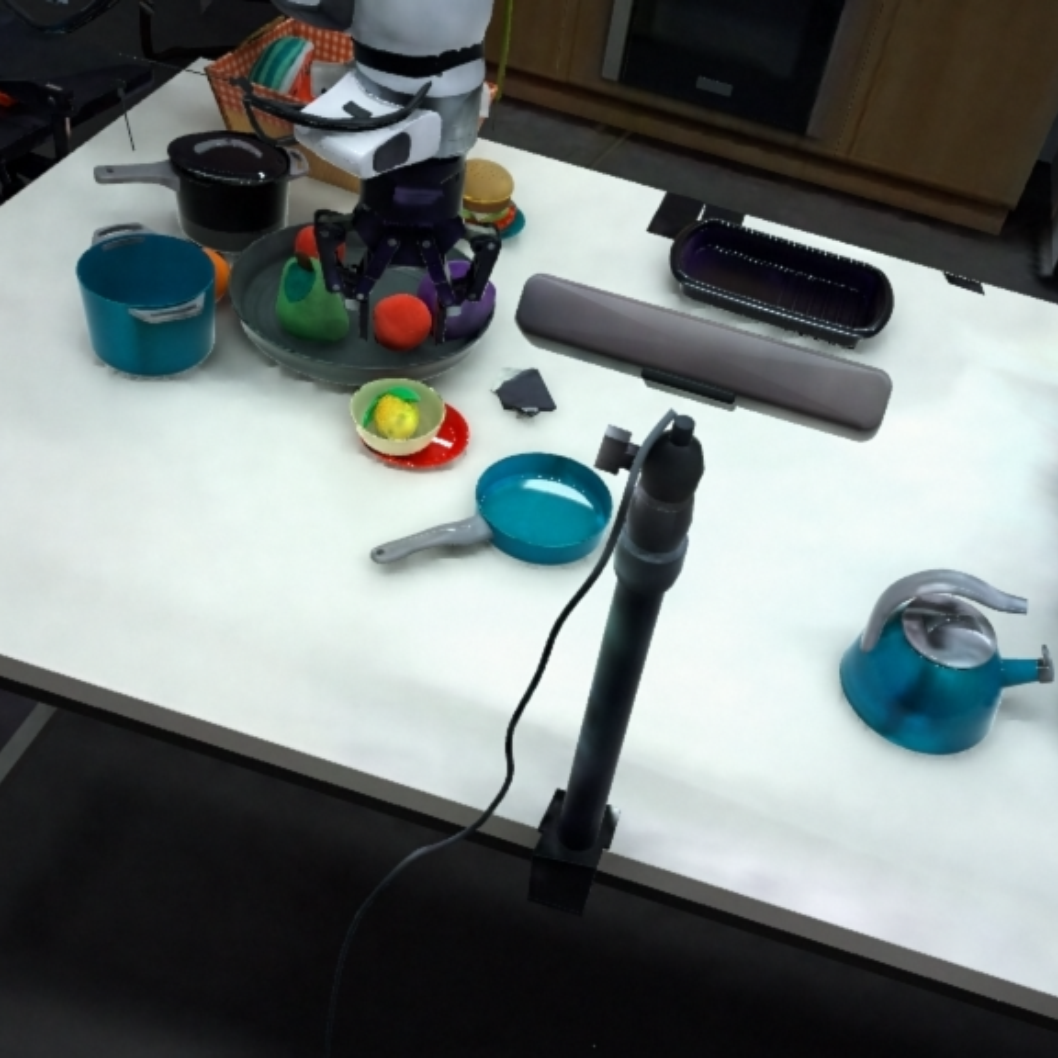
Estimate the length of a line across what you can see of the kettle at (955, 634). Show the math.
Physical size ≈ 7.0 cm
Edge pixels: (905, 609), (993, 653)
Size in the image = √((993 − 905)² + (653 − 609)²) = 98 px
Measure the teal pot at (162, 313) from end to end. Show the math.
Physical size ≈ 10.8 cm
Edge pixels: (80, 299), (214, 299)
Size in the image = 214 − 80 = 134 px
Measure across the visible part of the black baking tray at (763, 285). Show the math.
Physical size ≈ 24.6 cm
Edge pixels: (670, 249), (890, 316)
Size in the image = √((890 − 670)² + (316 − 249)²) = 230 px
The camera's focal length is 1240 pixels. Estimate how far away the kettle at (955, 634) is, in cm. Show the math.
Distance from the camera = focal length × physical size / size in the image = 1240 × 7.0 / 98 = 88.6 cm
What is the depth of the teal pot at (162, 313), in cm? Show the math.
Distance from the camera = focal length × physical size / size in the image = 1240 × 10.8 / 134 = 99.9 cm
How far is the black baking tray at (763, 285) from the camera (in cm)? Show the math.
Distance from the camera = focal length × physical size / size in the image = 1240 × 24.6 / 230 = 132.6 cm
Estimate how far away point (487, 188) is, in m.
1.31
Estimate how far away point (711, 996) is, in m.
1.58
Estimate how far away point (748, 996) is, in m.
1.59
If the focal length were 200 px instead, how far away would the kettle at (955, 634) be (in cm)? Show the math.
Distance from the camera = focal length × physical size / size in the image = 200 × 7.0 / 98 = 14.3 cm
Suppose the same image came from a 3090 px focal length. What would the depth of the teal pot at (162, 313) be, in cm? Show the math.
Distance from the camera = focal length × physical size / size in the image = 3090 × 10.8 / 134 = 249.0 cm
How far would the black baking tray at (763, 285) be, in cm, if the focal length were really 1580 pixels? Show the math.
Distance from the camera = focal length × physical size / size in the image = 1580 × 24.6 / 230 = 169.0 cm
